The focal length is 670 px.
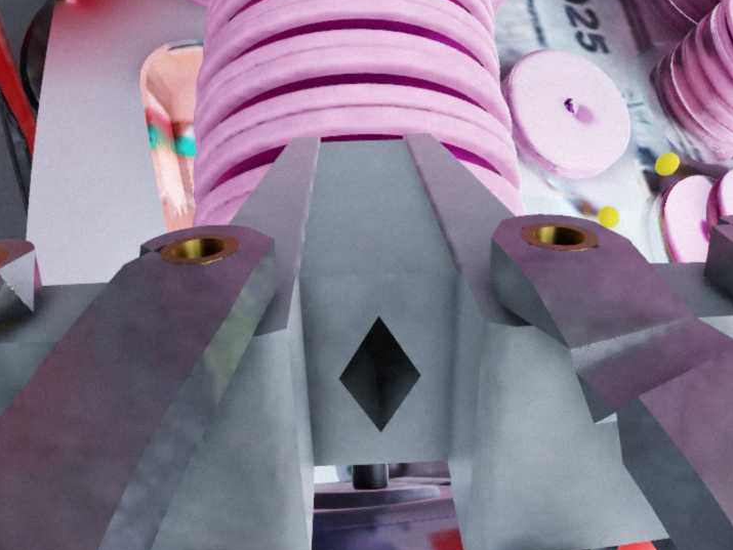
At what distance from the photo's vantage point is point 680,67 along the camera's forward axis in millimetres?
396

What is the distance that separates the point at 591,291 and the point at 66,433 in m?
0.03

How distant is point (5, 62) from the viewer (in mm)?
650

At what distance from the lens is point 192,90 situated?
1.187ft

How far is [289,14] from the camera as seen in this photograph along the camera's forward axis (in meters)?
0.15

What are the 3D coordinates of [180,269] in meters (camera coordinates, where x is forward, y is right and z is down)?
(0.044, -0.013, 0.000)

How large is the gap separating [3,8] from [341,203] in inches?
47.91

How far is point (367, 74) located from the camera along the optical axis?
14.5 cm

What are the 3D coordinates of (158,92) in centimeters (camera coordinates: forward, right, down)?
(34.7, -11.5, -10.2)

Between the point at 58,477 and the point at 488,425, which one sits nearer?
the point at 58,477

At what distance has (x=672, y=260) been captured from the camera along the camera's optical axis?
37.9cm

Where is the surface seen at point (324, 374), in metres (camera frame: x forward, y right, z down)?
(0.061, -0.004, 0.009)

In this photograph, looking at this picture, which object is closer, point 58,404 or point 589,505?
point 58,404

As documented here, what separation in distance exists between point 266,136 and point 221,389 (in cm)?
11.2

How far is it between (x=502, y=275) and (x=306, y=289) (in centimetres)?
1.9

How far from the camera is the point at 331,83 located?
0.14m

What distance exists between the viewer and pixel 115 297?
0.04 m

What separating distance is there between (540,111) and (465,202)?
0.34 m

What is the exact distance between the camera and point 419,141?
10.2 cm
